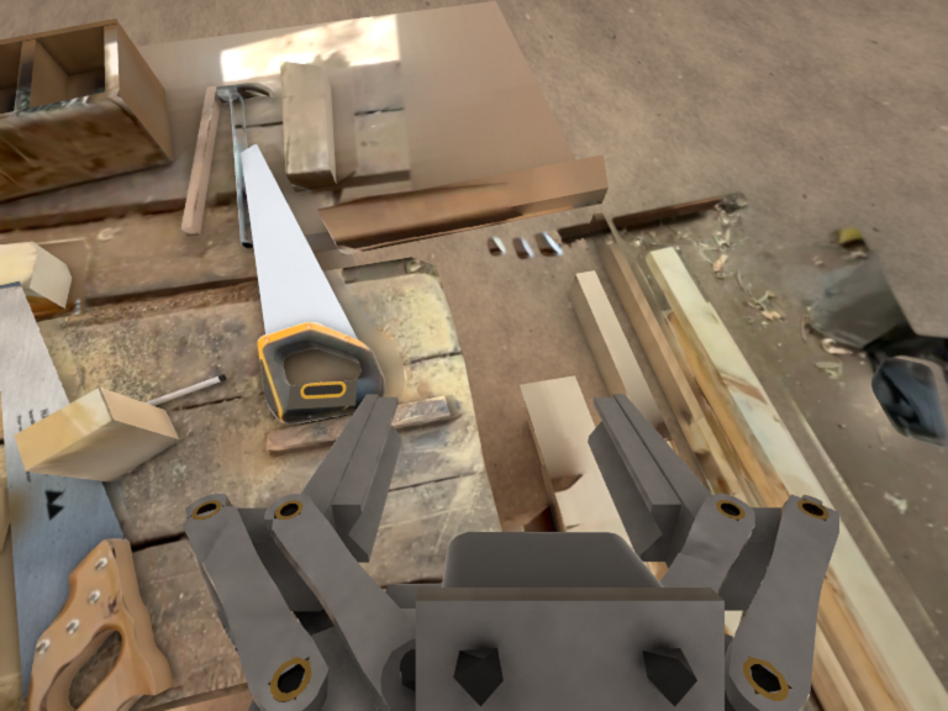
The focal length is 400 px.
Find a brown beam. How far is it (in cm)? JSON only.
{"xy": [349, 222], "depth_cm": 61.8}
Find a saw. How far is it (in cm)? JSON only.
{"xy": [288, 316], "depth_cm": 53.8}
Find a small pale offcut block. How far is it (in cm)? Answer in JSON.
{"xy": [80, 427], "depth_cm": 38.9}
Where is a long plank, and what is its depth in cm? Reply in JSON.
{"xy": [727, 480], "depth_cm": 126.7}
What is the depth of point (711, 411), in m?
1.361
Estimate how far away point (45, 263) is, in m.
0.576
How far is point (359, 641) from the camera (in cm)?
6.7
